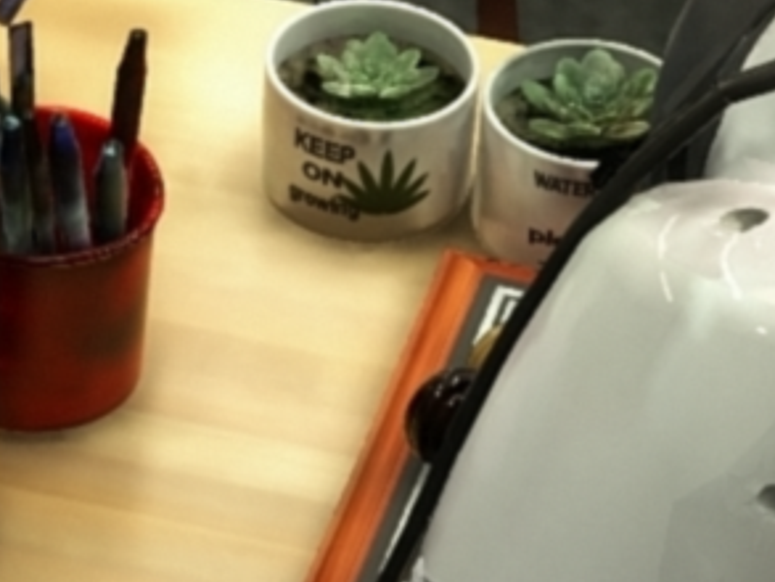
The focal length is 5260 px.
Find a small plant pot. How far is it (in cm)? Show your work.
Position in the image: (384, 107)
Edge pixels: (362, 243), (375, 0)
Span in the image = sqrt((375 - 362)^2 + (243 - 0)^2) = 243 px
Actual span: about 9.5 cm
Depth = focal length * actual span / span in the image = 5260 * 9.5 / 243 = 205.6 cm
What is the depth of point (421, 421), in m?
1.778
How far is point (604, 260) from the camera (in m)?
1.150
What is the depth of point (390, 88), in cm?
192.4
